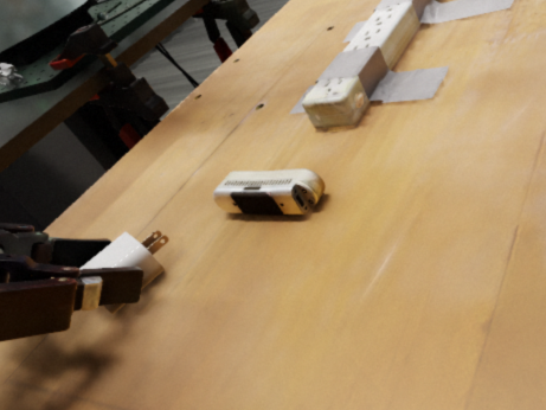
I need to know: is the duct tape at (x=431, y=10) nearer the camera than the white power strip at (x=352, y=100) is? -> no
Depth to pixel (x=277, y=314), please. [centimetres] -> 31.2 cm, roughly.
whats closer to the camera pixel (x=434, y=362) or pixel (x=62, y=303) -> That would be pixel (x=434, y=362).
